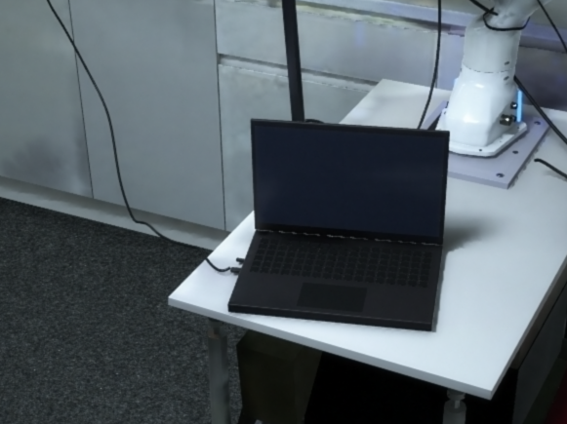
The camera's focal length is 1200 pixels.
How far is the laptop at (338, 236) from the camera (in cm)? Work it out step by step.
True size ≈ 35.4 cm
Opposite edges: (330, 321), (349, 124)
Size in pixels = √((349 − 330)² + (321 − 124)²) = 198 px
Distance = focal length × true size / size in pixels = 1200 × 35.4 / 198 = 214.5 cm
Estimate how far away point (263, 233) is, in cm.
227.6
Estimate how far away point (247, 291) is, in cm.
212.1
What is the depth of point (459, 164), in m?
2.467
